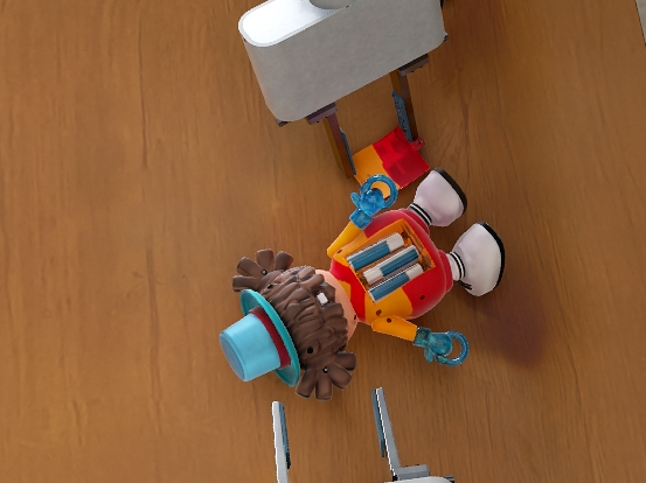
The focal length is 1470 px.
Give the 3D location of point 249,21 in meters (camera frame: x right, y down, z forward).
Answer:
(-0.057, -0.171, 1.144)

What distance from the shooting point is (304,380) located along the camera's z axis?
1.160 m

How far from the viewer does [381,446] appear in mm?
1092

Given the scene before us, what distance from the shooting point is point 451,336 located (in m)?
1.197

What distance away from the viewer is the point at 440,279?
1.181 metres

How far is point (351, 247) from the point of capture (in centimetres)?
118.7

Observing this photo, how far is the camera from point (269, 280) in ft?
3.883

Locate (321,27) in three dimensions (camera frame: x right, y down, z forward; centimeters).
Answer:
(-0.1, -16.5, 113.3)

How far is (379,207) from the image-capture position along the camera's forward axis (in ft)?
3.897

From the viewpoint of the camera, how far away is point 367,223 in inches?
46.94

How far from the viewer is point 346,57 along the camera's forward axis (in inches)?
45.94
